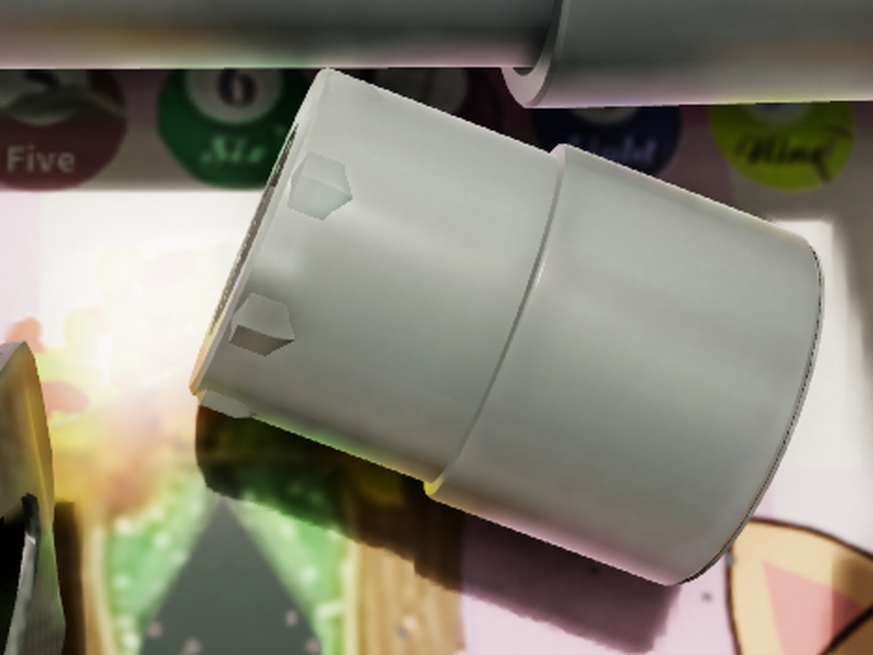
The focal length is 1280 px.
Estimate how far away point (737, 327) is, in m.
0.097
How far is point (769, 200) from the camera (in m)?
0.137
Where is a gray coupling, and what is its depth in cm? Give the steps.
Position in the image: (435, 249)
Edges: (250, 225), (792, 434)
Size in pixels = √((792 − 250)² + (434 − 225)²) = 581 px
True size ≈ 4.4 cm
Depth = focal length × true size / size in pixels = 1280 × 4.4 / 581 = 9.7 cm
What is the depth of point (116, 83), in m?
0.130
